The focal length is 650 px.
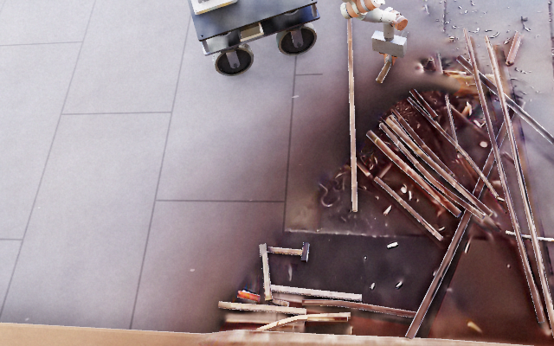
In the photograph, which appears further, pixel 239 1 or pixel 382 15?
pixel 239 1

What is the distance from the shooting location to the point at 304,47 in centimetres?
300.7

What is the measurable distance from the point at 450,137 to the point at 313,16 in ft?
2.517

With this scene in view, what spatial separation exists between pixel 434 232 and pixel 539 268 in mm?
385

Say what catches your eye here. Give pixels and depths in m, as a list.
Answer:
- long thin pole (467, 41): 2.831 m
- long straight stick (464, 220): 2.440 m

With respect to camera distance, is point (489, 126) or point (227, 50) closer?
point (489, 126)

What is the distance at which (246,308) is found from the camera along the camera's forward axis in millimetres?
2419

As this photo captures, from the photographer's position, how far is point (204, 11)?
2.762m

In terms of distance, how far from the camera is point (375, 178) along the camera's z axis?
261.5 cm

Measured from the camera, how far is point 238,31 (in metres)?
2.776

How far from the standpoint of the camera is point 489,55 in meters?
2.778

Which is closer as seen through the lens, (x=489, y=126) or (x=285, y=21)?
(x=489, y=126)

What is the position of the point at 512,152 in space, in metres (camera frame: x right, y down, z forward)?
(0.924, -0.080, 2.534)

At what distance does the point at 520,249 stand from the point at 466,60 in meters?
0.910

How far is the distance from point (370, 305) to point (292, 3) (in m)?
1.269

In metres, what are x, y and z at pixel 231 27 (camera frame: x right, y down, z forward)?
(-0.189, -0.606, 2.689)

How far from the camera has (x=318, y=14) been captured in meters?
2.764

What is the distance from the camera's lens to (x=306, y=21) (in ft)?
9.038
